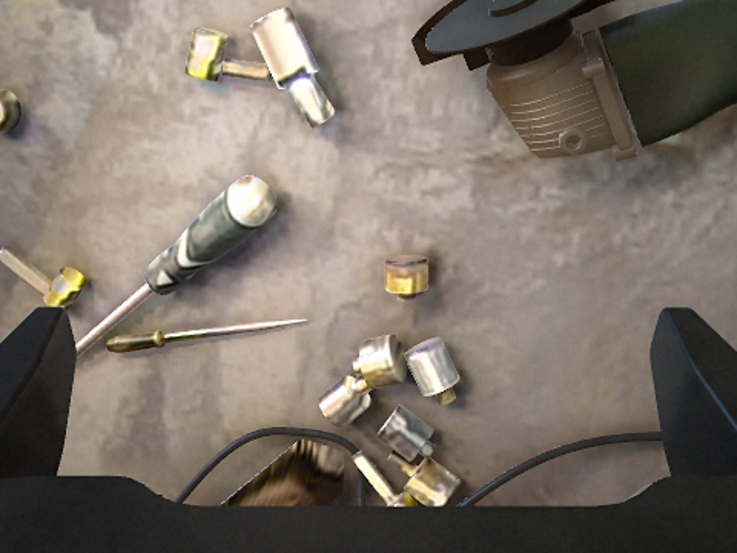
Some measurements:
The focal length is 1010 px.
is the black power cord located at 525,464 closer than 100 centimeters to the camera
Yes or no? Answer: Yes.
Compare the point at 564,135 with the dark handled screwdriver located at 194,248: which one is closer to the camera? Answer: The point at 564,135.
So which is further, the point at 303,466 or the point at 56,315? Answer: The point at 303,466.
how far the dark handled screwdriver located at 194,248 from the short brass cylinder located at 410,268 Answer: 14.2 centimeters.
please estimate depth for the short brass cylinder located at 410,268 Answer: 61.7 centimeters.
